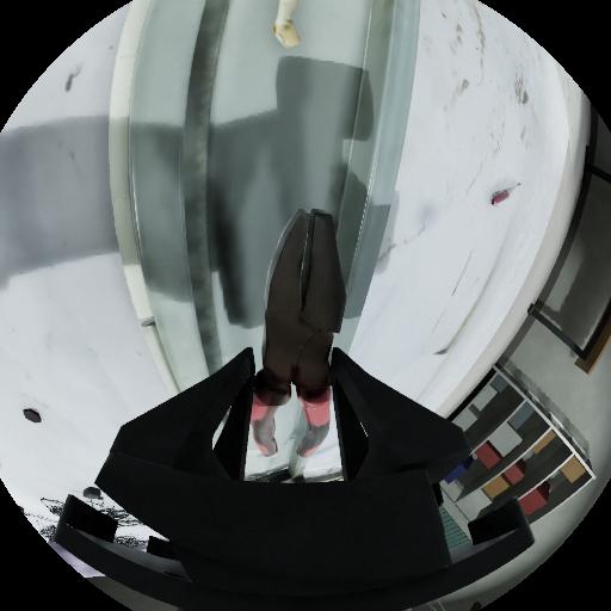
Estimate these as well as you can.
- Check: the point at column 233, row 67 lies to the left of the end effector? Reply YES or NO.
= YES.
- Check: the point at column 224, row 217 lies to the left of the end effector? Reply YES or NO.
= YES.
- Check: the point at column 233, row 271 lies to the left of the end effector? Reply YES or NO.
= YES.
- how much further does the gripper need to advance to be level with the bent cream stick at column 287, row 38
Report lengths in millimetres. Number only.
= 16
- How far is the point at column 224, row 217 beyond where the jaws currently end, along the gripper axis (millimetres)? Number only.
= 24
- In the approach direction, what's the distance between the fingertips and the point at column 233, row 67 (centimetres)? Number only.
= 1.6
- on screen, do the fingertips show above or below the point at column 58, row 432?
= Above.
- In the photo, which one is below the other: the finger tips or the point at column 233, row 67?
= The finger tips.
